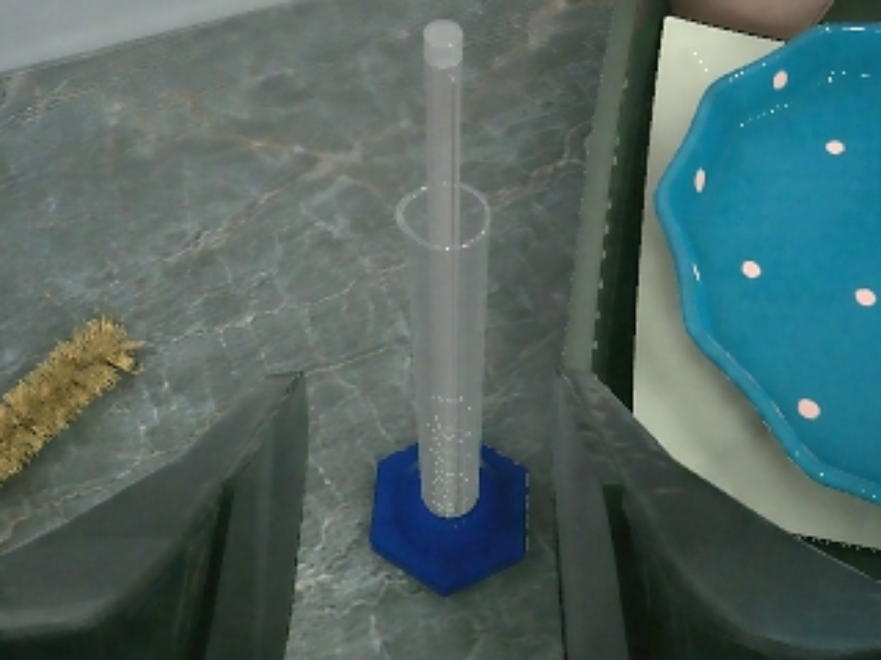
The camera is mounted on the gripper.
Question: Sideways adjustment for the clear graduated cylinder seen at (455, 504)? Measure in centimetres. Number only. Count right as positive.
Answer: 0.8

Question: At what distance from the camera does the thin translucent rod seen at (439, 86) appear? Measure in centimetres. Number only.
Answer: 21.3

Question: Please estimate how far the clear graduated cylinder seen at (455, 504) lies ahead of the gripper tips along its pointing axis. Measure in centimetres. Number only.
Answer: 9.1

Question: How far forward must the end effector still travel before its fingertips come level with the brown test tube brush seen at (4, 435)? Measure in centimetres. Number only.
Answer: 12.3

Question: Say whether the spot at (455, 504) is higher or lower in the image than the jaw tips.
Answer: lower

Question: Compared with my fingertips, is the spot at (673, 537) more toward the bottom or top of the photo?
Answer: bottom

